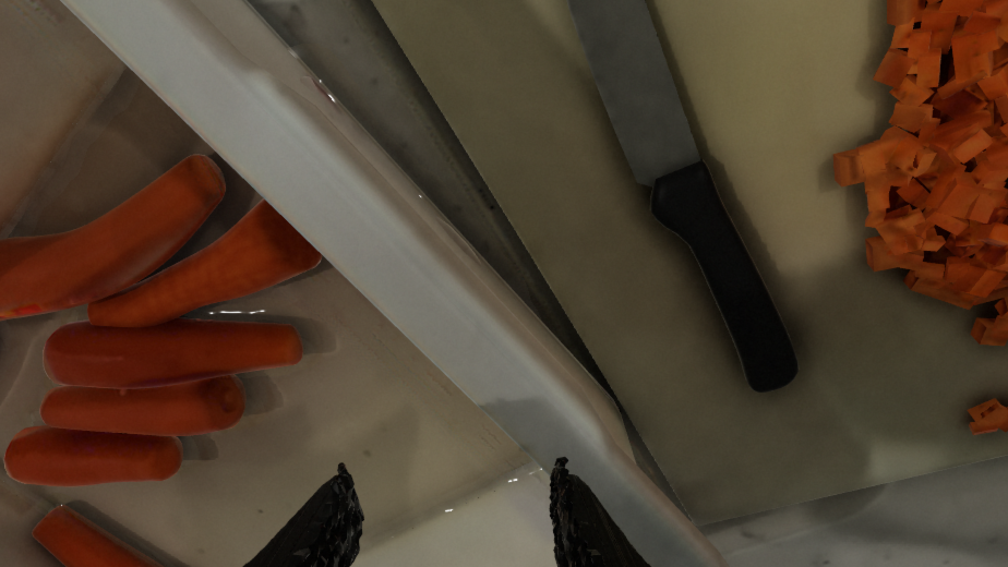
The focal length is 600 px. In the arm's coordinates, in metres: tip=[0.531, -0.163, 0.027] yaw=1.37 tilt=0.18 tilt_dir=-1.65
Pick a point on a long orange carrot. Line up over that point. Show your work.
Long orange carrot: pixel (158, 222)
Where the gripper would land: (490, 368)
Error right in the image ≈ -0.131 m
Error up in the image ≈ 0.015 m
Image right, in the arm's axes = (cos(yaw), sin(yaw)) = (cos(1.37), sin(1.37)) = (0.199, 0.980)
Image up, in the arm's axes = (-sin(yaw), cos(yaw)) = (-0.980, 0.199)
Move = error right × image right + error up × image up = -0.131 × (0.199, 0.980) + 0.015 × (-0.980, 0.199) = (-0.041, -0.125) m
New position = tip + move = (0.531, -0.163) + (-0.041, -0.125) = (0.490, -0.288) m
Distance to move = √((-0.041)² + (-0.125)²) = 0.132 m
Already lined up (within 0.02 m)? 0.132 ≥ 0.02, so no
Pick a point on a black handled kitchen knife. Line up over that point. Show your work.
Black handled kitchen knife: pixel (714, 239)
Where the gripper would land: (490, 368)
Error right in the image ≈ 0.062 m
Error up in the image ≈ 0.024 m
Image right, in the arm's axes = (cos(yaw), sin(yaw)) = (cos(1.37), sin(1.37)) = (0.199, 0.980)
Image up, in the arm's axes = (-sin(yaw), cos(yaw)) = (-0.980, 0.199)
Move = error right × image right + error up × image up = 0.062 × (0.199, 0.980) + 0.024 × (-0.980, 0.199) = (-0.011, 0.066) m
New position = tip + move = (0.531, -0.163) + (-0.011, 0.066) = (0.520, -0.097) m
Distance to move = √((-0.011)² + 0.066²) = 0.067 m
Already lined up (within 0.02 m)? 0.067 ≥ 0.02, so no
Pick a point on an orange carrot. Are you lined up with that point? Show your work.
Orange carrot: pixel (147, 356)
Where the gripper would land: (490, 368)
Error right in the image ≈ -0.150 m
Error up in the image ≈ -0.045 m, after correcting for the viewing angle (in raw pixels, the point is above the landing spot)
Image right, in the arm's axes = (cos(yaw), sin(yaw)) = (cos(1.37), sin(1.37)) = (0.199, 0.980)
Image up, in the arm's axes = (-sin(yaw), cos(yaw)) = (-0.980, 0.199)
Move = error right × image right + error up × image up = -0.150 × (0.199, 0.980) + (-0.045) × (-0.980, 0.199) = (0.014, -0.156) m
New position = tip + move = (0.531, -0.163) + (0.014, -0.156) = (0.545, -0.319) m
Distance to move = √(0.014² + (-0.156)²) = 0.157 m
Lined up (within 0.02 m)? 0.157 ≥ 0.02, so no
